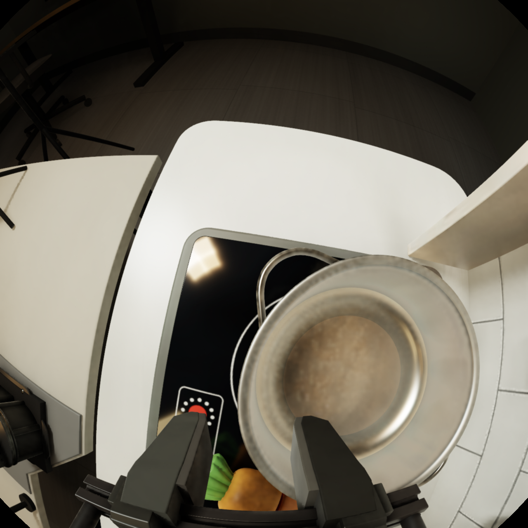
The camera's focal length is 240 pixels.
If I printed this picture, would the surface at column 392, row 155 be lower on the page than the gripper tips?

No

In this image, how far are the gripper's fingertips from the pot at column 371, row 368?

0.09 meters

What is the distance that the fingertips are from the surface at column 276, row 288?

0.09 meters

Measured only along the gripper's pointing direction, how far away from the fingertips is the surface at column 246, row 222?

0.10 meters

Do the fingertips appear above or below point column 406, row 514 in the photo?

Above

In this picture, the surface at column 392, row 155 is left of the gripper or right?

Right

